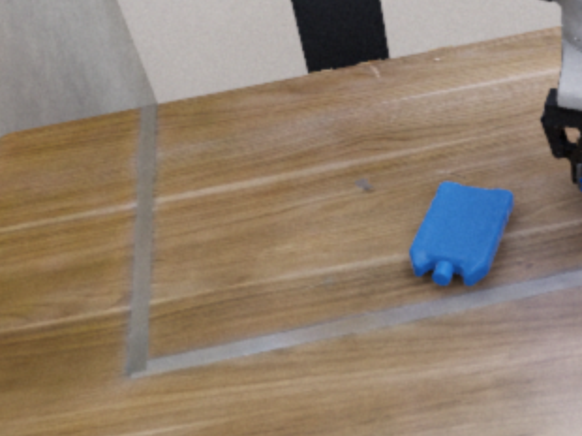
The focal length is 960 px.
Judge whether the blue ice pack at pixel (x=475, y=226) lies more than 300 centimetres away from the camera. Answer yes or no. no
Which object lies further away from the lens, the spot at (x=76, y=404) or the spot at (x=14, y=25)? the spot at (x=14, y=25)
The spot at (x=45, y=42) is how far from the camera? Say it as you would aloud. one hundred sixty-nine centimetres
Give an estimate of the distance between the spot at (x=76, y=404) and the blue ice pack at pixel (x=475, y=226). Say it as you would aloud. forty-six centimetres
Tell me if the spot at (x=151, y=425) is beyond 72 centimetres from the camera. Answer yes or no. yes
